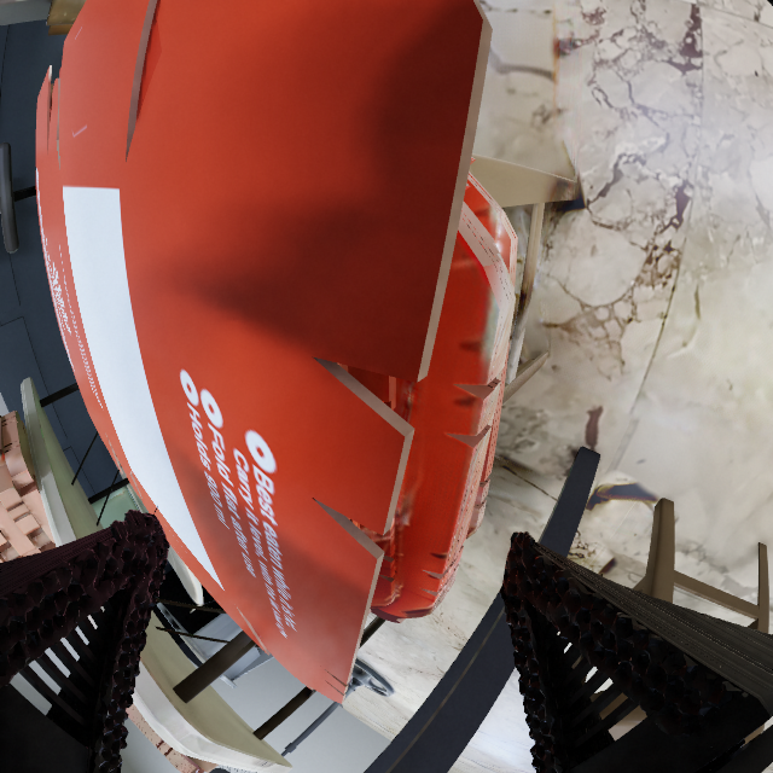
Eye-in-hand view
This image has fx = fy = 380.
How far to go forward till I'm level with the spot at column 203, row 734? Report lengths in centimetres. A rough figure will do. Something like 5 cm.
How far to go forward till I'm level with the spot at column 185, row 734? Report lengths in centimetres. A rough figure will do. Something like 4 cm.
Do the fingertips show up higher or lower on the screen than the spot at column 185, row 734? In the camera image, the fingertips appear higher than the spot at column 185, row 734.
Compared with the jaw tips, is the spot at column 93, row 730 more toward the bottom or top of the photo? The spot at column 93, row 730 is nearer the bottom of the photo than the jaw tips.
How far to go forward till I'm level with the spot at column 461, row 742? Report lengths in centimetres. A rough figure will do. Something like 3 cm.
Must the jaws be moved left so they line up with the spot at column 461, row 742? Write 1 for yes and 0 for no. 0
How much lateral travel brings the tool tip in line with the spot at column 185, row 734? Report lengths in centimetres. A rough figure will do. Just about 19 cm to the left.
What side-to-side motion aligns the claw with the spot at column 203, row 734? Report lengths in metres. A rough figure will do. I'd say 0.18 m to the left.
